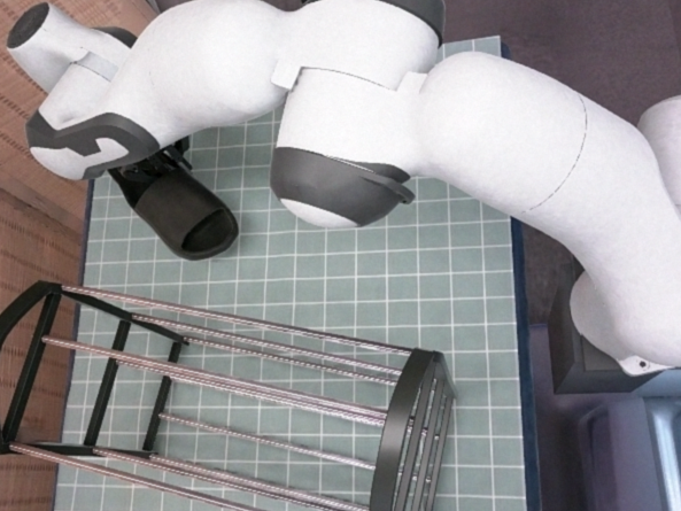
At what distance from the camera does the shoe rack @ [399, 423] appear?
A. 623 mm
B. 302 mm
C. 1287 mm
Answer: A. 623 mm
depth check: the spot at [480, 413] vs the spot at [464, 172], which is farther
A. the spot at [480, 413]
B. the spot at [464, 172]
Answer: A. the spot at [480, 413]
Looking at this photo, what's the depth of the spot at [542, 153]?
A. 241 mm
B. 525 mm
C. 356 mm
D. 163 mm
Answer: B. 525 mm
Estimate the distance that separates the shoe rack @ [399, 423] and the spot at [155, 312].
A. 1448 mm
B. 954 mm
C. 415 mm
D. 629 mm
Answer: D. 629 mm
